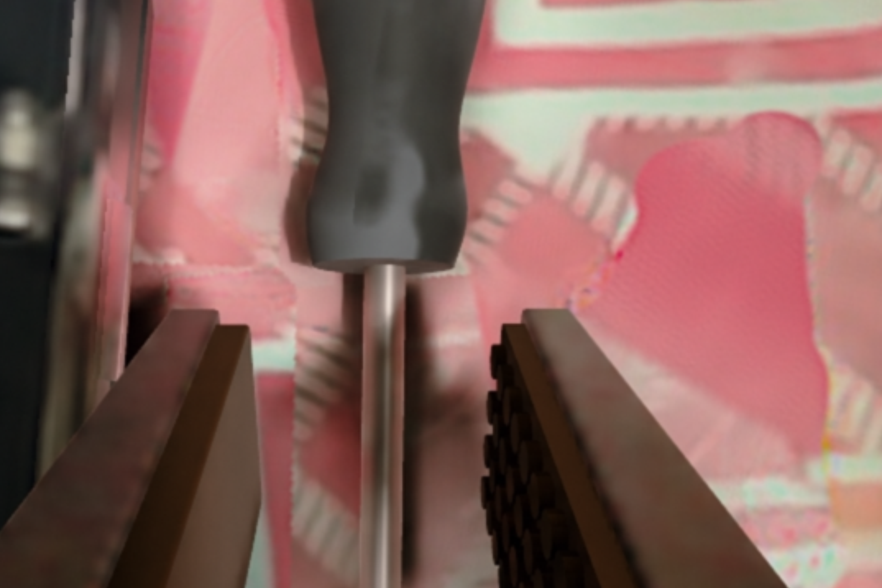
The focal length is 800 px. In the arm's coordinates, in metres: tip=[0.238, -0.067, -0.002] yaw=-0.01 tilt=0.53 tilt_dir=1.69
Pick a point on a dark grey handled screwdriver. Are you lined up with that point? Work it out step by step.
Dark grey handled screwdriver: pixel (419, 28)
Going straight down, the gripper lands at: (383, 420)
Offset right in the image ≈ 0.005 m
Offset up in the image ≈ 0.046 m
Image right, in the arm's axes = (cos(yaw), sin(yaw)) = (cos(-0.01), sin(-0.01)) = (1.000, -0.010)
Image up, in the arm's axes = (-sin(yaw), cos(yaw)) = (0.010, 1.000)
Move = offset right × image right + offset up × image up = 0.005 × (1.000, -0.010) + 0.046 × (0.010, 1.000) = (0.005, 0.046) m
Goal = tip + move = (0.238, -0.067) + (0.005, 0.046) = (0.243, -0.021) m
Distance to move = √(0.005² + 0.046²) = 0.046 m
Lined up (within 0.02 m)? 0.046 ≥ 0.02, so no
